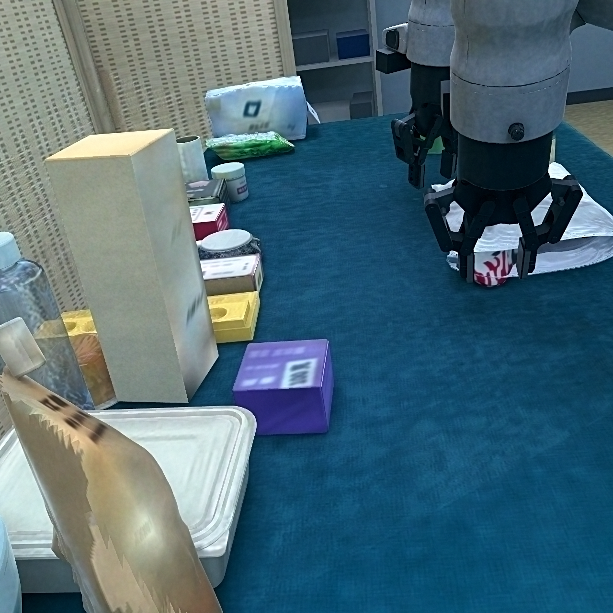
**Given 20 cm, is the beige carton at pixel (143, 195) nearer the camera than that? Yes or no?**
no

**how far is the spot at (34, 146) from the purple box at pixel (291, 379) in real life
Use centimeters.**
111.6

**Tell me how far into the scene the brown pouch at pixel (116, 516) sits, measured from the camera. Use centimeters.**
25.0

